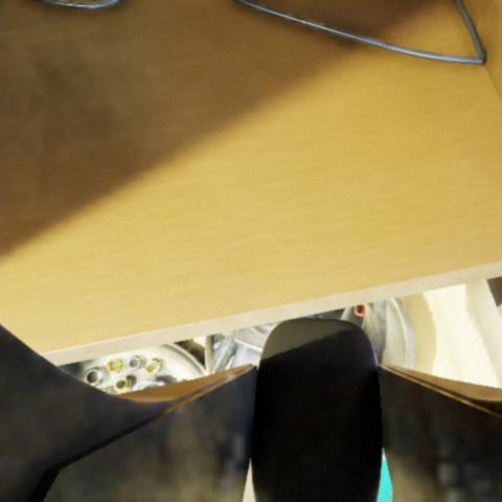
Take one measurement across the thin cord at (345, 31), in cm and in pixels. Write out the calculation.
Physical size ≈ 12.6 cm
Endpoints: (249, 7), (477, 64)
Size in the image = √((477 - 249)² + (64 - 7)²) = 235 px
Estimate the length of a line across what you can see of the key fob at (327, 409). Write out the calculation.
Physical size ≈ 3.2 cm
Endpoints: (254, 409), (381, 409)
Size in the image = 381 - 254 = 127 px
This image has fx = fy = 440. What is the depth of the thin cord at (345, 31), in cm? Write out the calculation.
Depth = focal length × physical size / size in the image = 440 × 12.6 / 235 = 23.6 cm
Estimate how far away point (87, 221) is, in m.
0.19
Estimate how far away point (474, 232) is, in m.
0.19
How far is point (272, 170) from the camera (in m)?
0.20
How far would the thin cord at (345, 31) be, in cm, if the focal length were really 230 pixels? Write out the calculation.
Depth = focal length × physical size / size in the image = 230 × 12.6 / 235 = 12.3 cm
